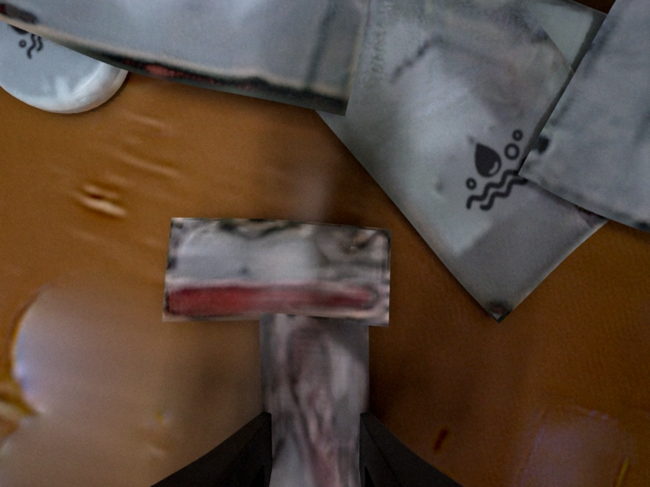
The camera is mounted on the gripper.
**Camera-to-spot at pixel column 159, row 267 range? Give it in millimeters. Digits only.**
79

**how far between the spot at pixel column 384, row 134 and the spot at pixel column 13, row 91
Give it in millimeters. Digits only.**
114

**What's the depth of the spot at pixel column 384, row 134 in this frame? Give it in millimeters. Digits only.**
72

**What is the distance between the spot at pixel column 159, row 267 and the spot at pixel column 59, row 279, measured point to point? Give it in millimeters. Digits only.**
33

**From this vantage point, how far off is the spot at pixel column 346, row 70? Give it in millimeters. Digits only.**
69

